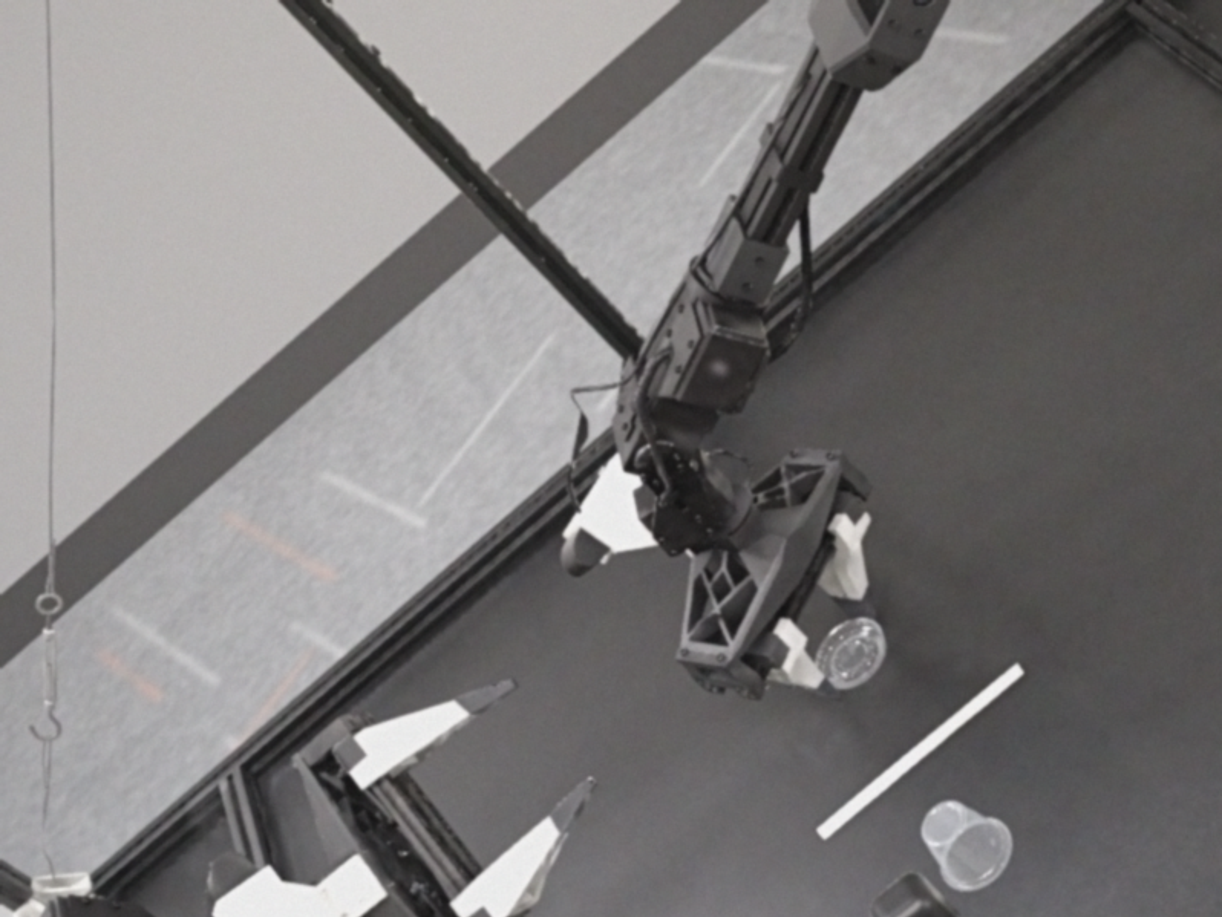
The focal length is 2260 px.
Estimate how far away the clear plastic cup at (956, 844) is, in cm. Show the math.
Real size ≈ 4.8 cm
Edge pixels: (922, 829), (1004, 867)
Size in the image = √((1004 − 922)² + (867 − 829)²) = 90 px
Depth = focal length × real size / size in the image = 2260 × 4.8 / 90 = 120.5 cm
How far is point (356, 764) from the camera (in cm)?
114.7
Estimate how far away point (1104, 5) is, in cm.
156.3
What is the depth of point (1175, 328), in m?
1.36
